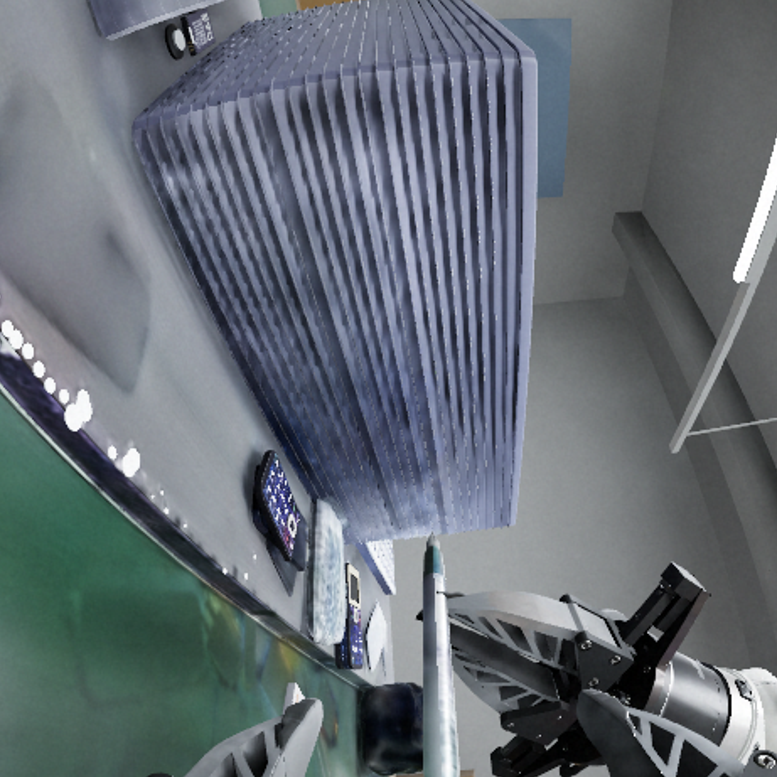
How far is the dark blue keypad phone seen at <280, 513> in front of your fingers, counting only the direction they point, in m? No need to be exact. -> Looks like 0.24 meters.
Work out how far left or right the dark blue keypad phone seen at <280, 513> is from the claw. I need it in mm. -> Something like 118 millimeters to the left.
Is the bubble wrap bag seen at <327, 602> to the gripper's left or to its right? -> It's left for the bubble wrap bag seen at <327, 602>.
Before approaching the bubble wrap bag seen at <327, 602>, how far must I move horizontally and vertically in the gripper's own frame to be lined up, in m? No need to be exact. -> To center the bubble wrap bag seen at <327, 602> on the tool axis, the gripper moves 0.10 meters to the left and 0.10 meters down.
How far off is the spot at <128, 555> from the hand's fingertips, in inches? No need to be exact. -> It measures 8 inches.
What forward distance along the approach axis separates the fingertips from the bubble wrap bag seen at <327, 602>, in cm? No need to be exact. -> About 31 centimeters.
